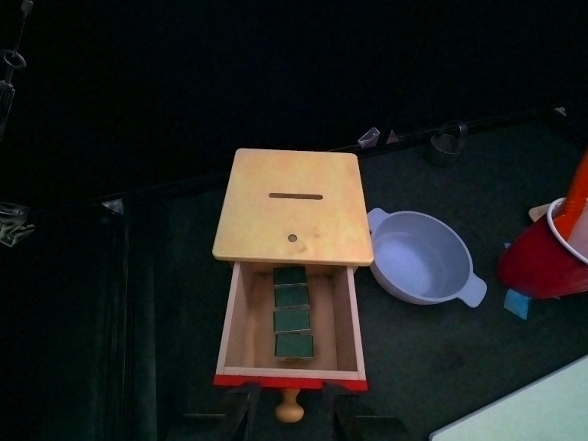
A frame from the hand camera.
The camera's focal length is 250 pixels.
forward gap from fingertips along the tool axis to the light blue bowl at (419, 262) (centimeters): 17.5
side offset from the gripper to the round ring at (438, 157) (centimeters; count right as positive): 26.2
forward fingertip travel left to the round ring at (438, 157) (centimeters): 26.7
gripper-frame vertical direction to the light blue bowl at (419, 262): up
